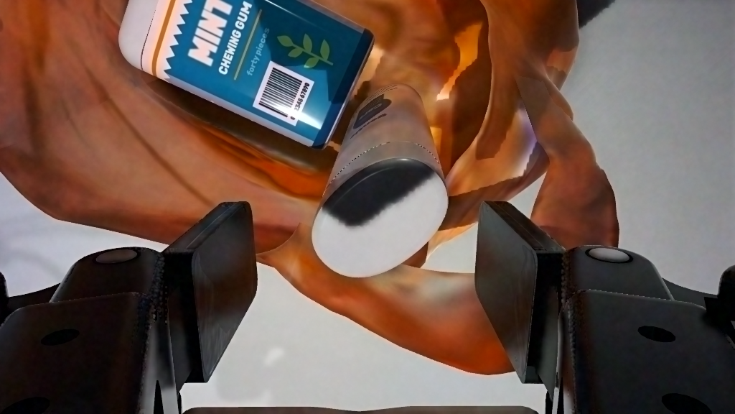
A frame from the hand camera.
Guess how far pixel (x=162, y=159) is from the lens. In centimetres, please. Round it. 21
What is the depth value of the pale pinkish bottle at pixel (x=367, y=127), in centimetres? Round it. 17
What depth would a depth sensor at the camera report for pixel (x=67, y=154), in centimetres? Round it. 17
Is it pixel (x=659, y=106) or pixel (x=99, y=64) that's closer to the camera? pixel (x=99, y=64)
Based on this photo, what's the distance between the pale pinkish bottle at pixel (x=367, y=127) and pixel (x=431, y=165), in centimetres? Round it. 5
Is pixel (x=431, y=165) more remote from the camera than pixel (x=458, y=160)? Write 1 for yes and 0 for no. 0
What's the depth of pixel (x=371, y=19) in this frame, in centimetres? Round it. 23
